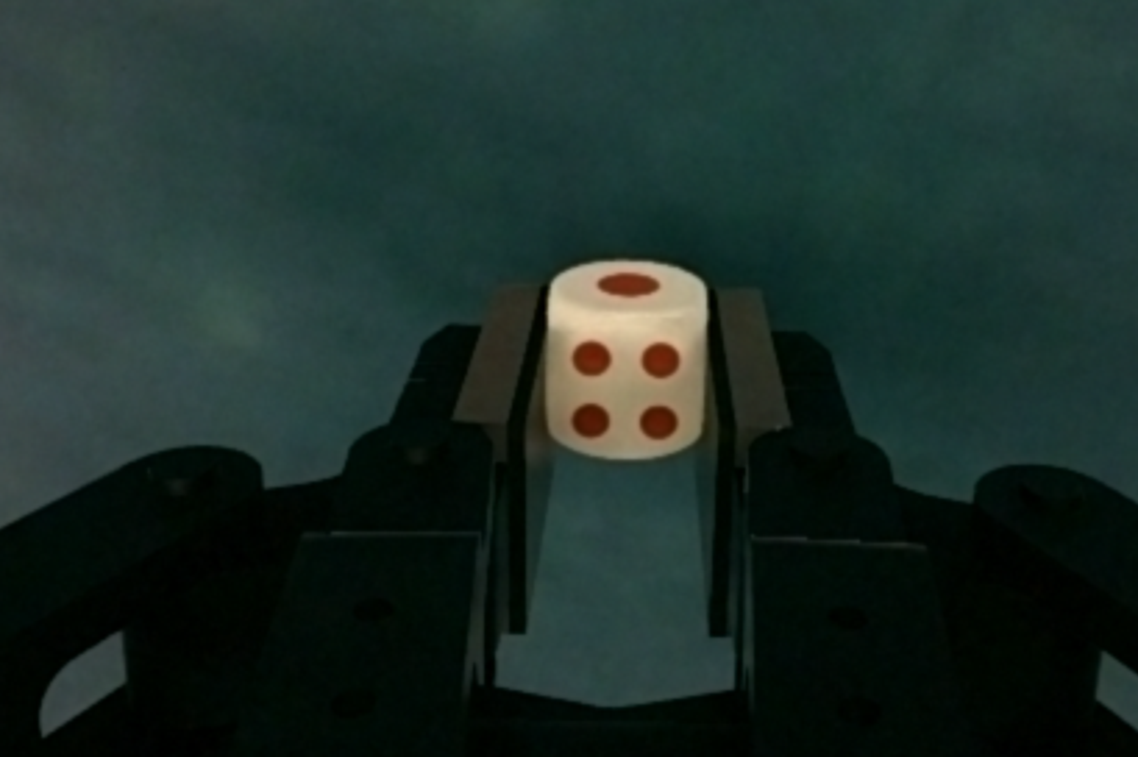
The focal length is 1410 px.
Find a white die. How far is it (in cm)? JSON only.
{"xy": [619, 357], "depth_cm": 14.5}
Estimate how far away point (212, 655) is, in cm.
11.1
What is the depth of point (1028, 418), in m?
0.194
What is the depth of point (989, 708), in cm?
11.4
